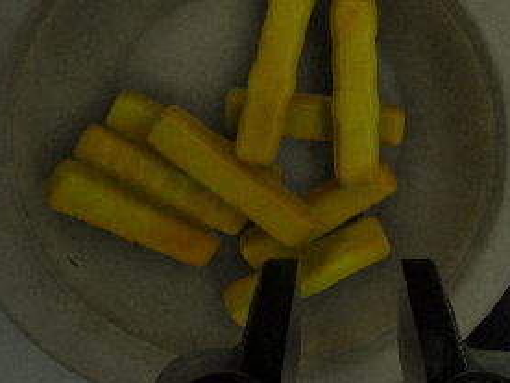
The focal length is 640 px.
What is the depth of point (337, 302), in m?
0.207
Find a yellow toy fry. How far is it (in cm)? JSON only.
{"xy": [145, 217], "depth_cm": 18.1}
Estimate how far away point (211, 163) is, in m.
0.175
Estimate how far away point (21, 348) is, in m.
0.220
